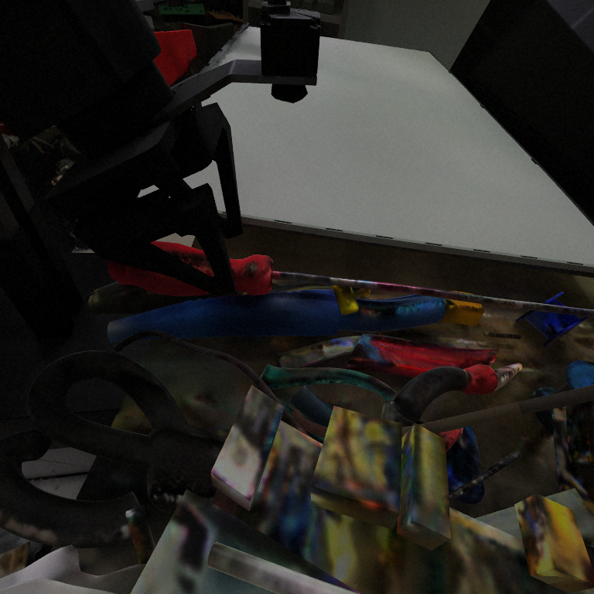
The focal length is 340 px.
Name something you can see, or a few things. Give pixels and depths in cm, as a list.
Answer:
- blue spool (552, 332): 30.1 cm
- long red screwdriver (257, 281): 24.4 cm

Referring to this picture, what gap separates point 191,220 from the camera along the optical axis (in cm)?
16.0

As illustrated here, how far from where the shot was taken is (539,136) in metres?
0.597

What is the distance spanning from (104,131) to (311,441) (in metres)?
0.163

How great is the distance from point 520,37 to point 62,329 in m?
1.302

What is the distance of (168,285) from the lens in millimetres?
235

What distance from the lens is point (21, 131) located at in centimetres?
14.2

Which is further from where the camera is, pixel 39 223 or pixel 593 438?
pixel 39 223

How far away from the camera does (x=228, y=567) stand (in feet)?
0.265

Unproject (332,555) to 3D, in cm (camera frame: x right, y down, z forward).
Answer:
(1.2, 8.5, 11.2)

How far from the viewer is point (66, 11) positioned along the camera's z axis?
0.380 feet

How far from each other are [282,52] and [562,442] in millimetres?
248

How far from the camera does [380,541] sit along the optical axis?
116mm

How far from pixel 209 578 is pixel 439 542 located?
66 mm

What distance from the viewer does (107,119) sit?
15.0 centimetres

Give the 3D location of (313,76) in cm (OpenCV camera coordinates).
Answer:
(0.7, -9.9, 15.3)

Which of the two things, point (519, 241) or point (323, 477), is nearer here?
point (323, 477)

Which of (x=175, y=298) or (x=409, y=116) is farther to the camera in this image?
(x=409, y=116)
